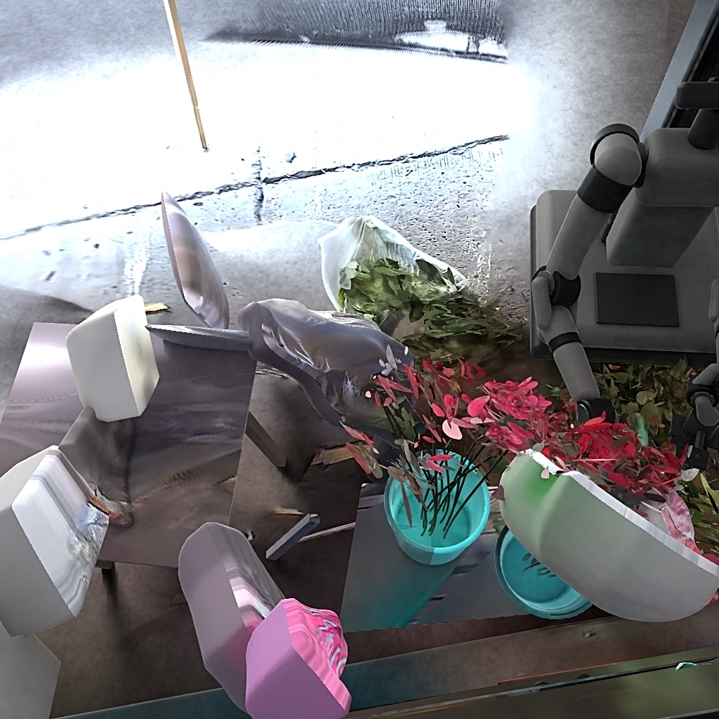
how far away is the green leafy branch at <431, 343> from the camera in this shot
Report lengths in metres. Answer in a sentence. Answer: Seen from the camera, the green leafy branch at <431, 343> lies at a depth of 1.78 m.
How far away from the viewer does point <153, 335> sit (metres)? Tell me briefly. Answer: The picture puts point <153, 335> at a depth of 1.36 m.
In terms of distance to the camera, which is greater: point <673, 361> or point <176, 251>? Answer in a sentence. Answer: From the camera's viewpoint, the farther of point <673, 361> and point <176, 251> is point <673, 361>.
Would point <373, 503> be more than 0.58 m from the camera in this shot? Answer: yes
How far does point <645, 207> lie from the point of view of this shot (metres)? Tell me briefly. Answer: Point <645, 207> is at a depth of 1.37 m.
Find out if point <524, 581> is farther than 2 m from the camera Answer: no
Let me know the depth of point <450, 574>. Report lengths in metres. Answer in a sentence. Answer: Seen from the camera, point <450, 574> lies at a depth of 1.36 m.
